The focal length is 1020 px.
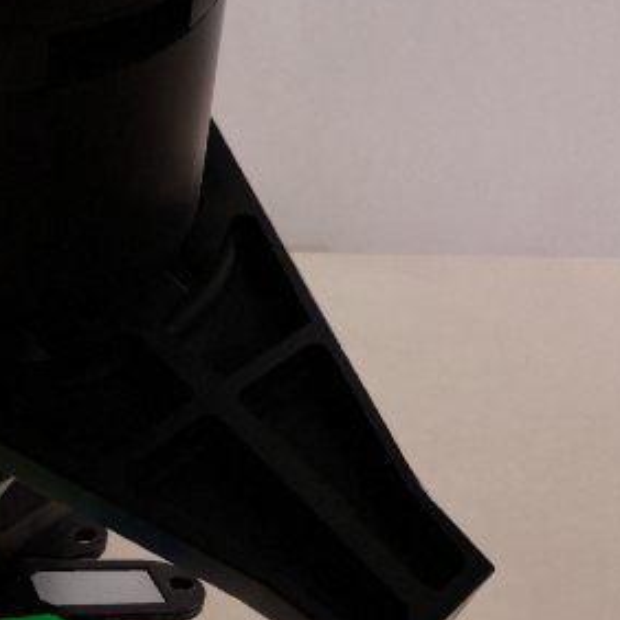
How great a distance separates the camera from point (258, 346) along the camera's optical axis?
0.13 meters

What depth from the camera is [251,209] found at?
0.14 meters

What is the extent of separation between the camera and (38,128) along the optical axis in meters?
0.10

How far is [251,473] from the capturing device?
0.376 feet

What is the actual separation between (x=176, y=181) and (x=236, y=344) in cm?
2.2

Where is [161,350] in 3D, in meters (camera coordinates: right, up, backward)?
(-0.017, -0.005, -0.119)

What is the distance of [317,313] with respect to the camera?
0.13 meters

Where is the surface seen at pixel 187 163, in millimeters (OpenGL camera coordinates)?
(-14, 16, -119)

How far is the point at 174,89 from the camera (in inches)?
4.17

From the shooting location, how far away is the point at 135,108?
0.10 metres

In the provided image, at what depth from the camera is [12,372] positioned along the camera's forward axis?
115 millimetres

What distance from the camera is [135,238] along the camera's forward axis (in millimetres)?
117

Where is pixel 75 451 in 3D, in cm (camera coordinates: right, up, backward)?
(-2.6, -1.6, -11.4)
